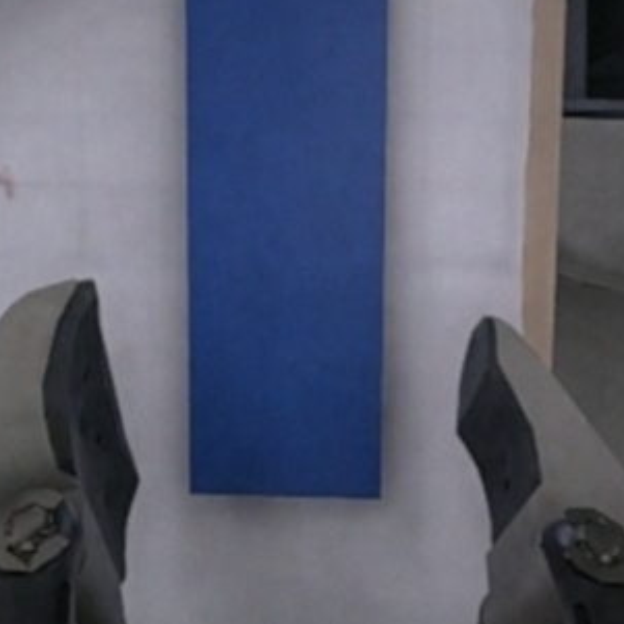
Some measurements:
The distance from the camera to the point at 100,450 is 3.7 inches.
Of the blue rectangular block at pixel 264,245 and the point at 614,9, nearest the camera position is the blue rectangular block at pixel 264,245.
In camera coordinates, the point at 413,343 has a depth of 6.2 inches.
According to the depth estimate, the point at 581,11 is 21.7 inches from the camera.
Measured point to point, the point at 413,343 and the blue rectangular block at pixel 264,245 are 2.0 inches apart.
